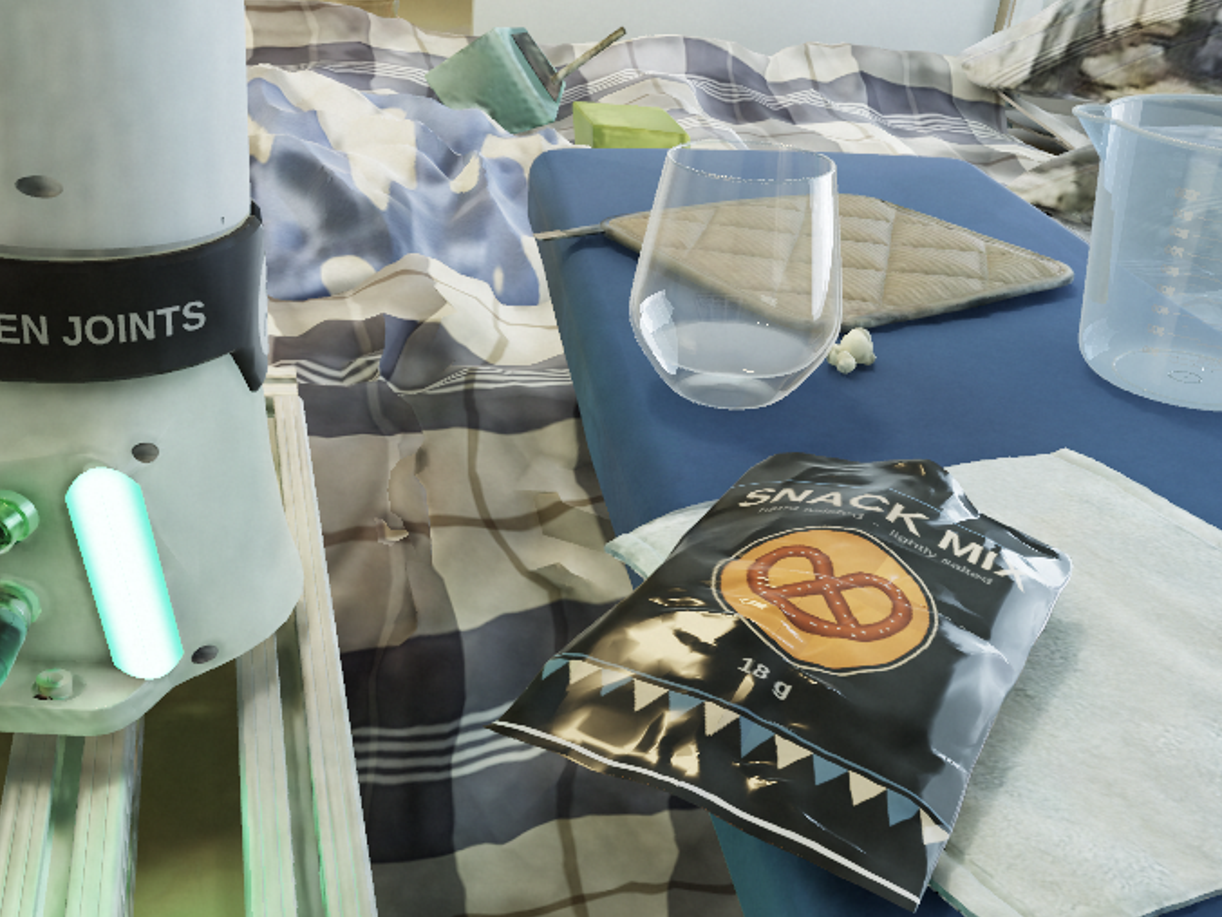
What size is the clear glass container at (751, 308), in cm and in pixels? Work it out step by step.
True span ≈ 12.0 cm
Edge pixels: (735, 139), (735, 408)
Apparent span = 408 - 139 = 269 px
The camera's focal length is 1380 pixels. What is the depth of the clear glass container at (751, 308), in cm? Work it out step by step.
Depth = focal length × true span / apparent span = 1380 × 12.0 / 269 = 61.6 cm
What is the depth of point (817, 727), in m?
0.368
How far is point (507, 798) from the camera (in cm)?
95.9
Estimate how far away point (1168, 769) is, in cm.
39.8
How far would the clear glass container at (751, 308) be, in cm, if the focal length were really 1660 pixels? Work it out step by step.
Depth = focal length × true span / apparent span = 1660 × 12.0 / 269 = 74.1 cm
